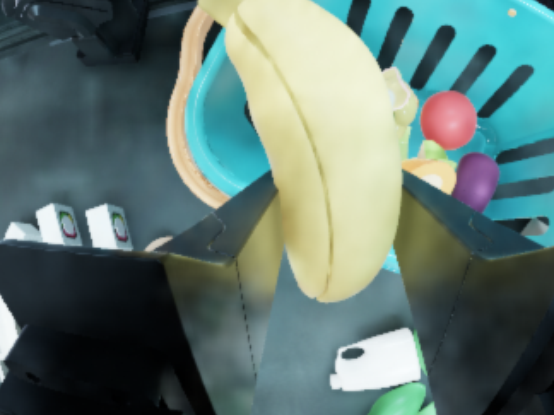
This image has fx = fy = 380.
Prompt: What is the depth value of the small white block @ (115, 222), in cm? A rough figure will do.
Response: 28

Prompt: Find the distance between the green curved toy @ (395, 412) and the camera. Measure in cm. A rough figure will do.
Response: 27

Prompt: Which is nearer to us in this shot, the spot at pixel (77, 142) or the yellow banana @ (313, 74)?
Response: yellow banana @ (313, 74)

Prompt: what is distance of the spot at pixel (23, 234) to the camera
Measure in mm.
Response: 279

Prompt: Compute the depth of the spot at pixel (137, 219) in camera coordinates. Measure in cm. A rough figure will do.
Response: 31

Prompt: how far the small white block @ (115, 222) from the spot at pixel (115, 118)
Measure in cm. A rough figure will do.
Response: 10

